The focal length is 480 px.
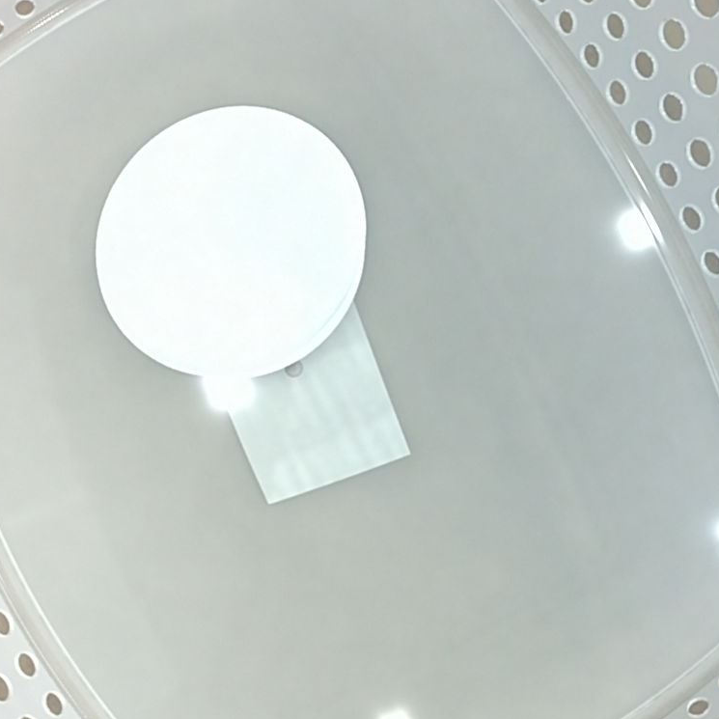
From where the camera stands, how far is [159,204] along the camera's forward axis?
0.080m

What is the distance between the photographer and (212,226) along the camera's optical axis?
0.262 feet

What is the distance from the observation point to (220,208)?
8.0 cm

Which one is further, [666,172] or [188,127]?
[666,172]

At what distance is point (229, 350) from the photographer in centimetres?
7.9

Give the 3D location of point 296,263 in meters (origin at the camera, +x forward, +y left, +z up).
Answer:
(0.080, 0.011, 0.016)

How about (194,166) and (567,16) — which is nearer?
(194,166)

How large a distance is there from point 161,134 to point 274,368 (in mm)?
51

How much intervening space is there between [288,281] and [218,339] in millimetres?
15

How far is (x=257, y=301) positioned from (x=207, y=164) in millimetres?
28

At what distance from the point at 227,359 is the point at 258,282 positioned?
0.014m

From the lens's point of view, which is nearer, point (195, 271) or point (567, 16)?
point (195, 271)

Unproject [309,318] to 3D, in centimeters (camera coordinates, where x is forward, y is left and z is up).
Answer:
(7.9, 0.8, 0.7)

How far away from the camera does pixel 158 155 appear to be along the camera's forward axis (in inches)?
3.16

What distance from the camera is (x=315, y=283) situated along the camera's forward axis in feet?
0.260

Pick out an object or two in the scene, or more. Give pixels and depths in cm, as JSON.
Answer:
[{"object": "white plastic basket", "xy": [465, 472], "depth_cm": 9.5}]

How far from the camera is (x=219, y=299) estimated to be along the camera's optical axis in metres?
0.079

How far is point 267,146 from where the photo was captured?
0.081m
